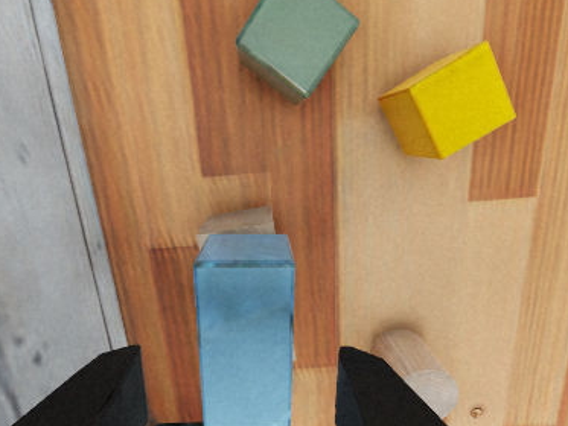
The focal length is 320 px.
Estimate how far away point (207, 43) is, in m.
0.128
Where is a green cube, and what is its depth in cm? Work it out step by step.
Pixel: (299, 26)
Edge pixels: (255, 7), (333, 61)
Size in the image = sqrt((333 - 255)**2 + (61 - 7)**2) = 95 px
Actual size ~ 3.0 cm
Depth = focal length * actual size / size in the image = 320 * 3.0 / 95 = 10.1 cm
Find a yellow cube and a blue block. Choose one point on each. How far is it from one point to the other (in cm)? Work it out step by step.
Yellow cube: pixel (434, 119), depth ~ 10.7 cm
Blue block: pixel (258, 298), depth ~ 9.3 cm
Offset in the image plane ~ 8.3 cm
Depth offset = 10.7 - 9.3 = 1.4 cm
Total distance = sqrt(offset in the image plane**2 + depth offset**2) = sqrt(8.3**2 + 1.4**2) = 8.4 cm
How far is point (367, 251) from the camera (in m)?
0.152
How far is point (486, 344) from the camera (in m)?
0.165
